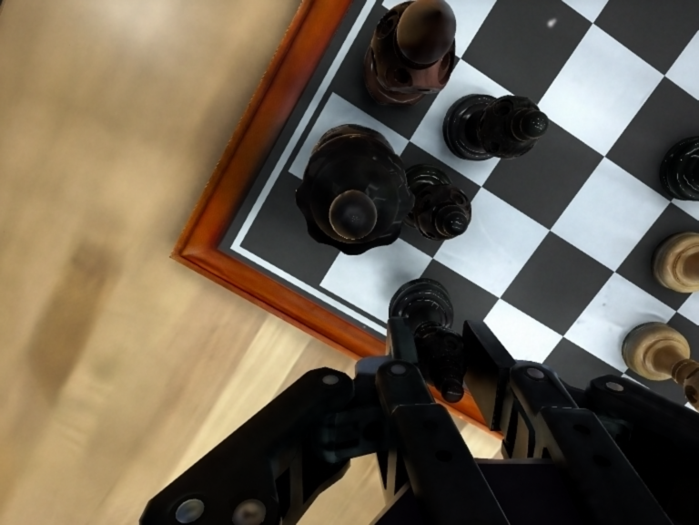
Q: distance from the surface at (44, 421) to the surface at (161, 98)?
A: Approximately 7.8 inches.
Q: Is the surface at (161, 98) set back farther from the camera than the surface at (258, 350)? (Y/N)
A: N.
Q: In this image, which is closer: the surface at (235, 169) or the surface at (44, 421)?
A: The surface at (235, 169).
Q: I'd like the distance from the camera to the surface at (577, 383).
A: Approximately 9.0 inches.
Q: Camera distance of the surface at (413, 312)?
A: Approximately 7.3 inches.
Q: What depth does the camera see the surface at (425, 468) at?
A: Approximately 3.1 inches.
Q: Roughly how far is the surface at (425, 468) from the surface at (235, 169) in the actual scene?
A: Approximately 6.4 inches.
